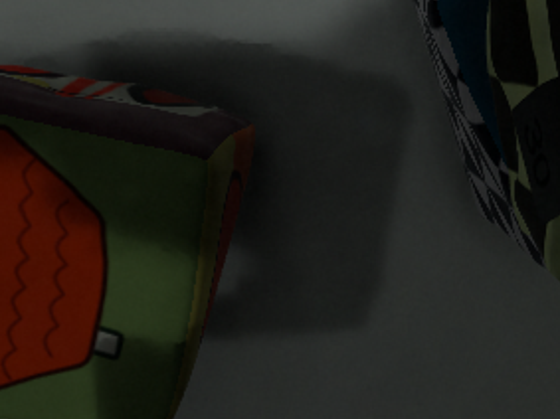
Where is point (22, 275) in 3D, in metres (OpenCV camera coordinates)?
(-0.062, 0.016, 0.281)

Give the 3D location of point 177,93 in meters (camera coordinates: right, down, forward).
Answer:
(-0.031, -0.035, 0.349)

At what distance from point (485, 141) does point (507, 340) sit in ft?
0.38

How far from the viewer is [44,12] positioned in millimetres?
345

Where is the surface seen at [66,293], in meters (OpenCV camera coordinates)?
(-0.052, 0.021, 0.283)

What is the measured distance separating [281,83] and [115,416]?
4.51 inches

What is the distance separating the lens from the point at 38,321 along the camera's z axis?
0.933 feet

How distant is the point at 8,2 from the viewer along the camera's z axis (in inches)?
13.56

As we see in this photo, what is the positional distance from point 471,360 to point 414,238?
0.149 ft

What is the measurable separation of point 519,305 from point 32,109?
6.60 inches

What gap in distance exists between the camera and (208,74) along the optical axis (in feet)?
1.14

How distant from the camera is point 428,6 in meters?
0.27

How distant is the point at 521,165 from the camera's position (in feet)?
0.80

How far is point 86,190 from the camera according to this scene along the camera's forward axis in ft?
0.90

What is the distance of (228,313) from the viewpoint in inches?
14.39

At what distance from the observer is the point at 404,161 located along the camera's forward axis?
1.154 feet
